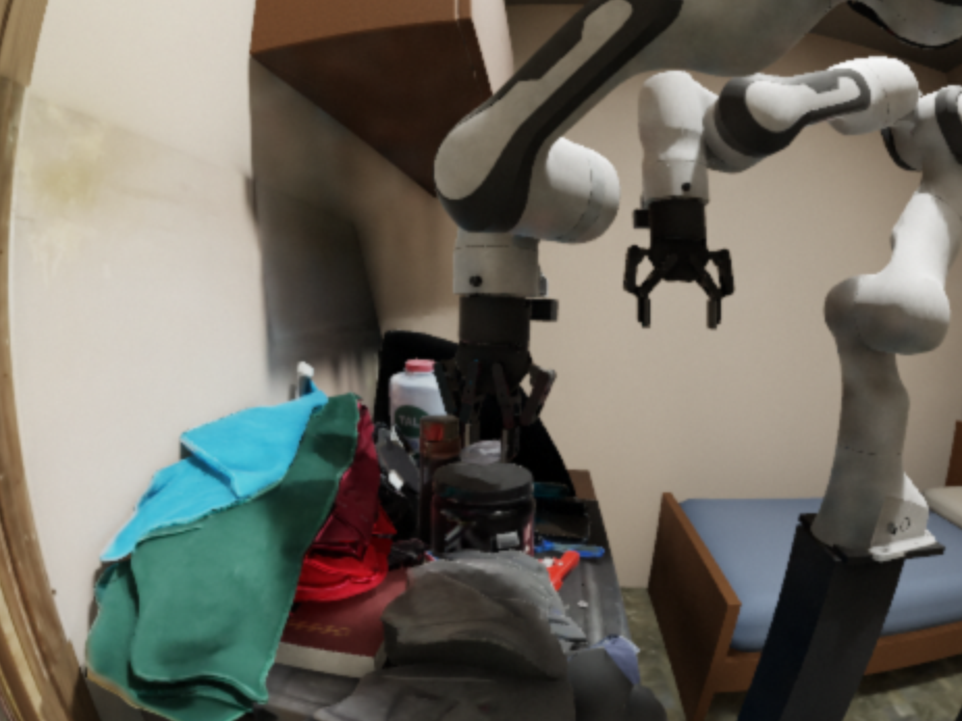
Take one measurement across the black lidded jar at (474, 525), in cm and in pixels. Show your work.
Actual size ≈ 11.6 cm
Opposite edges: (432, 525), (533, 525)
Size in pixels = 533 − 432 = 101 px
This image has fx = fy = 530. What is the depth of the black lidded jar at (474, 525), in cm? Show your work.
Depth = focal length × actual size ÷ size in pixels = 530 × 11.6 ÷ 101 = 60.9 cm
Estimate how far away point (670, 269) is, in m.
0.594
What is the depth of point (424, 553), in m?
0.579
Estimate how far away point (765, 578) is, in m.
1.470
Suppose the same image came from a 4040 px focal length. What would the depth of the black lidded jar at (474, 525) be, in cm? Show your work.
Depth = focal length × actual size ÷ size in pixels = 4040 × 11.6 ÷ 101 = 464.0 cm
